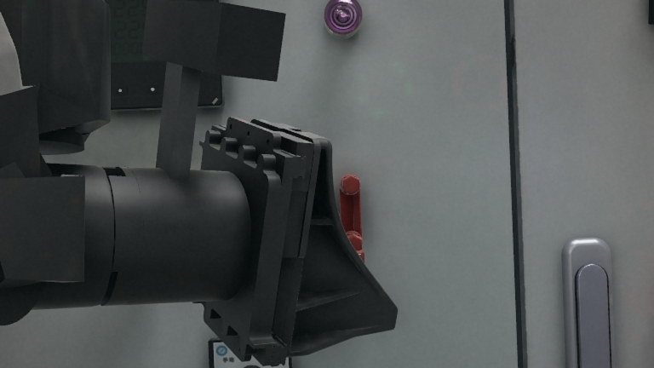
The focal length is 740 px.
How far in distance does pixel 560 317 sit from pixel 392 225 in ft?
0.385

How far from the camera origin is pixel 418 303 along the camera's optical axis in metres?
0.452

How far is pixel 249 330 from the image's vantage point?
302 millimetres

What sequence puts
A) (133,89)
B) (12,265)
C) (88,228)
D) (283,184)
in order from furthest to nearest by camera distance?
(133,89) → (283,184) → (88,228) → (12,265)

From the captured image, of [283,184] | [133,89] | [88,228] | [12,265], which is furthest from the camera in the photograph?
[133,89]

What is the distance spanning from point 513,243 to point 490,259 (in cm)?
2.1

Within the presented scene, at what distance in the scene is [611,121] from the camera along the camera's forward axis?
0.452 m

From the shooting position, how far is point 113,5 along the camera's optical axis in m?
0.438

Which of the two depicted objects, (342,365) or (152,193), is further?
(342,365)

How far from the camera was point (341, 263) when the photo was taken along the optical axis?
354 mm

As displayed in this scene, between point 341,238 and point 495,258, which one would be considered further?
point 495,258

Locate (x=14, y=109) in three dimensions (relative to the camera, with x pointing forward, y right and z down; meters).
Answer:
(0.216, -0.092, -0.022)

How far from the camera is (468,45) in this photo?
0.451 metres

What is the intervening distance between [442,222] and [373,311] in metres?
0.100

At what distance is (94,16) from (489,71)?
25.1 cm

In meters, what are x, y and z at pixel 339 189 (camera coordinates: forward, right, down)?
(0.451, 0.008, 0.003)

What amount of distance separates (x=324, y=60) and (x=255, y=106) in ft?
0.169

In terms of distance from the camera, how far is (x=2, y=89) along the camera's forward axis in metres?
0.209

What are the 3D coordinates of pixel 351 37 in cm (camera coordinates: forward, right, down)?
(45.1, 1.5, -8.9)

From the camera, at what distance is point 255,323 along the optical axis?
302 mm

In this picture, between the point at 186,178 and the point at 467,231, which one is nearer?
the point at 186,178

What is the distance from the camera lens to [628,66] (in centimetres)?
45.1

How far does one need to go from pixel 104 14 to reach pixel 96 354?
0.786ft
